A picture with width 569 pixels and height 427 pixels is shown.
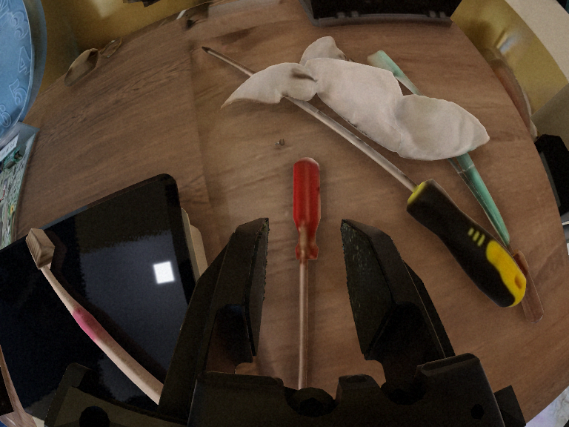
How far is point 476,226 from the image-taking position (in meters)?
0.112

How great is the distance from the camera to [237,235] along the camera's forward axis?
7.1 centimetres

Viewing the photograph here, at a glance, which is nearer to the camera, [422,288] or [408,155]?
[422,288]

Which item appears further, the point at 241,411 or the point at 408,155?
the point at 408,155

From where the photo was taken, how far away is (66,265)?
0.383 ft

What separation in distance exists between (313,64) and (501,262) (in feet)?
0.544

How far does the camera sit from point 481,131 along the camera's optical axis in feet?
0.388

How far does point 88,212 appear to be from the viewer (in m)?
0.121

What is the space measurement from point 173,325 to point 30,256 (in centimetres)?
13.8

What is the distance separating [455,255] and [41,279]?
0.875 ft

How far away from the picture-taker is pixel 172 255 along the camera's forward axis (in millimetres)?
113

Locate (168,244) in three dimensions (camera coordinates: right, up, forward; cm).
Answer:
(-5.6, -1.5, 11.4)

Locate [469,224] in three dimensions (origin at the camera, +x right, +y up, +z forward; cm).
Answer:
(10.0, -0.6, 11.3)

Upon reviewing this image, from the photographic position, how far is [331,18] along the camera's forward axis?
0.168m

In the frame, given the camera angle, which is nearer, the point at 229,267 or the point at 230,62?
the point at 229,267

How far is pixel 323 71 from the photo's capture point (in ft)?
0.459

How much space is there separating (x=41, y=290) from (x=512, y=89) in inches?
21.16
